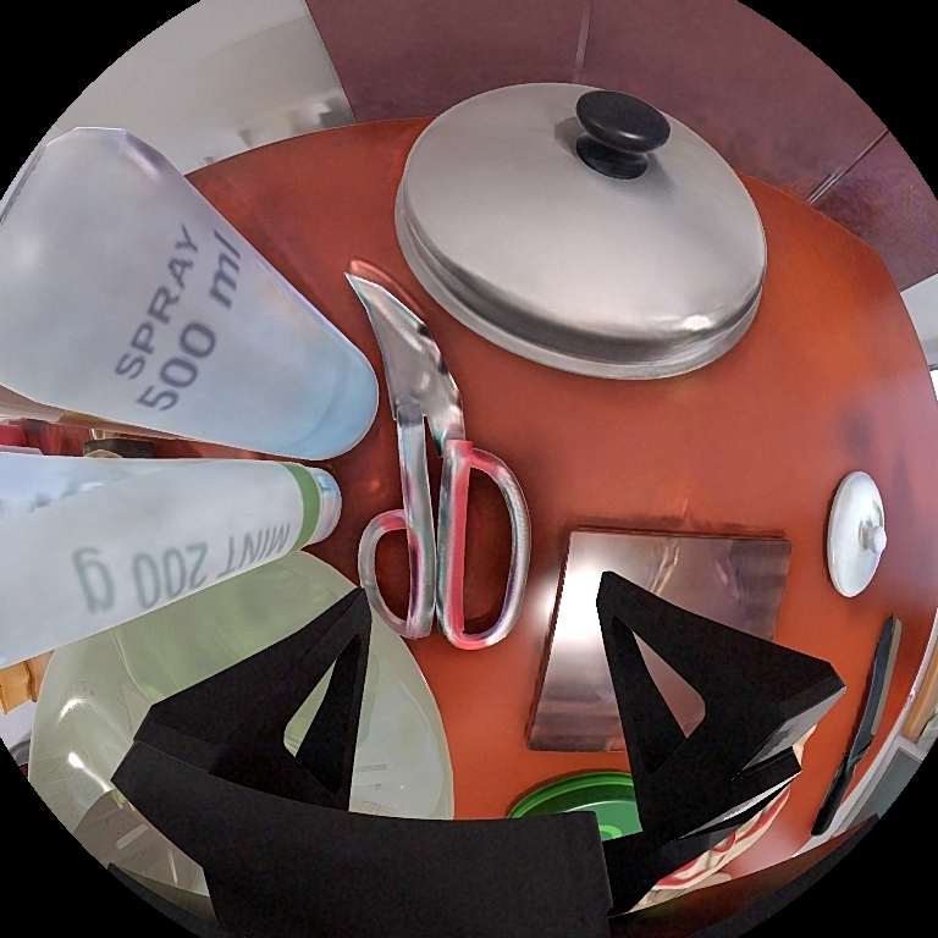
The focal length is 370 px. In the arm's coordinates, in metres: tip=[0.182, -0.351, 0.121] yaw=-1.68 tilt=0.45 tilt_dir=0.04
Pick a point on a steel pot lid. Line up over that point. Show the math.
Steel pot lid: pixel (654, 266)
Going straight down, the gripper lands at: (488, 554)
Offset right in the image ≈ 0.086 m
Offset up in the image ≈ 0.136 m
Image right, in the arm's axes = (cos(yaw), sin(yaw)) = (cos(-1.68), sin(-1.68)) = (-0.109, -0.994)
Image up, in the arm's axes = (-sin(yaw), cos(yaw)) = (0.994, -0.109)
Move = offset right × image right + offset up × image up = 0.086 × (-0.109, -0.994) + 0.136 × (0.994, -0.109) = (0.126, -0.100) m
Target = tip + move = (0.182, -0.351) + (0.126, -0.100) = (0.308, -0.451) m
Distance to move = √(0.126² + (-0.100)²) = 0.161 m
Lined up before the move (within 0.02 m)? 0.161 ≥ 0.02, so no
